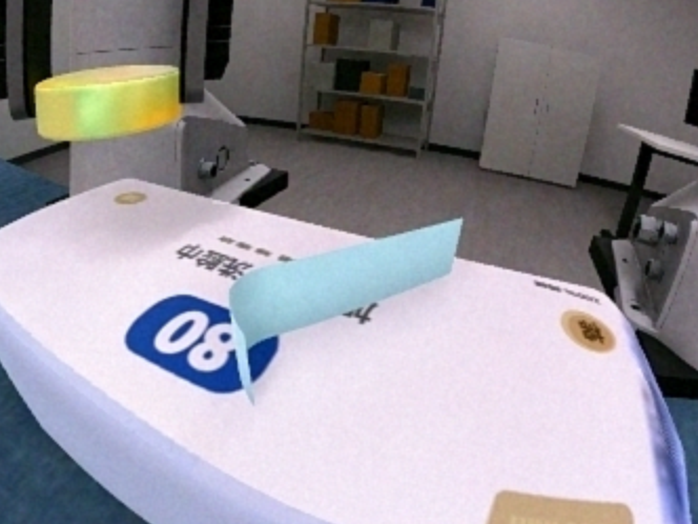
<question>Tell me which of the yellow round lid near 72,99 and point 152,226 is more distant from the lens.
(A) point 152,226
(B) the yellow round lid near 72,99</question>
<answer>A</answer>
<question>I need to know which is nearer the camera, point 87,196 or the light teal strip near 343,270.
(A) point 87,196
(B) the light teal strip near 343,270</question>
<answer>B</answer>
<question>Depth estimate for point 148,262, please.
(A) 32 millimetres
(B) 57 millimetres
(C) 102 millimetres
(D) 18 millimetres</question>
<answer>C</answer>
<question>Depth of point 141,440 from the viewer?
(A) 38 millimetres
(B) 58 millimetres</question>
<answer>B</answer>
